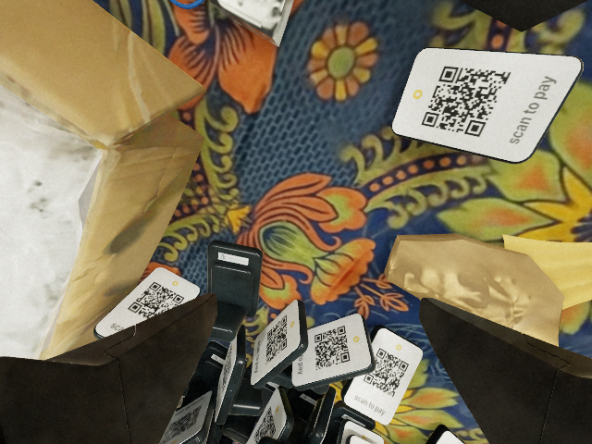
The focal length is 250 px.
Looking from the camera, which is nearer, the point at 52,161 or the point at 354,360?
the point at 52,161

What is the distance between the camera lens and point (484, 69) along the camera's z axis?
26.3 centimetres

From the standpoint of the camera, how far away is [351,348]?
16.59 inches

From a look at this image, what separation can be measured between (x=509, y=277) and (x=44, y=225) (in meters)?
0.608

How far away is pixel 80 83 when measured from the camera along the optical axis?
23.3 centimetres

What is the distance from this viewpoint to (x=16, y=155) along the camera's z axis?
244 millimetres

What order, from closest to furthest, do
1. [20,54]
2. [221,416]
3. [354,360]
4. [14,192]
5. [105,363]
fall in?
[105,363] < [20,54] < [14,192] < [354,360] < [221,416]

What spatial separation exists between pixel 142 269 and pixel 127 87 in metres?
0.366

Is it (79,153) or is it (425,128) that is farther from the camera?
(425,128)

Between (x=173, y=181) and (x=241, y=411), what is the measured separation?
44.2 centimetres

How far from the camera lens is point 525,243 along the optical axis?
37.4 centimetres

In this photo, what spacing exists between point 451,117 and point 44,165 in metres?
0.438

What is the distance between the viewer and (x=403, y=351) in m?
0.453

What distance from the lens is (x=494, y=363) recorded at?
0.069 meters

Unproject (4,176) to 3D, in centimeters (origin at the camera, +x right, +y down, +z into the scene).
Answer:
(-28.8, -4.5, 24.7)

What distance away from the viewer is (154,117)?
0.246m

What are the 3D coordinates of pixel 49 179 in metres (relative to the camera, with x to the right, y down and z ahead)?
(-0.255, -0.043, 0.258)
